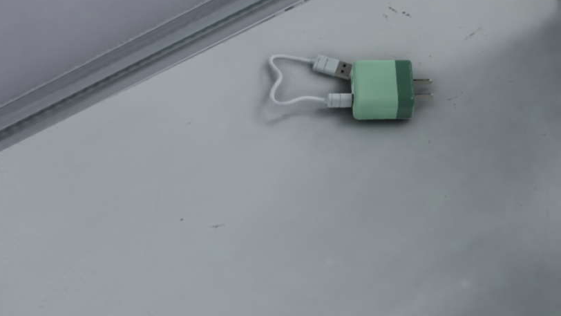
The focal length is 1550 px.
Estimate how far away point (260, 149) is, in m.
1.179
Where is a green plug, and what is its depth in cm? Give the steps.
Pixel: (372, 94)
Edge pixels: (391, 60), (392, 118)
Size in the image = sqrt((392 - 391)^2 + (118 - 60)^2) = 58 px
Real size ≈ 4.5 cm
Depth = focal length * real size / size in the image = 1550 * 4.5 / 58 = 120.3 cm
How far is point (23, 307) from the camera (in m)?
1.119
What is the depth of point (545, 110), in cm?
119.1
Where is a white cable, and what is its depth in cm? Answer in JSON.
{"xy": [282, 57], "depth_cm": 121.8}
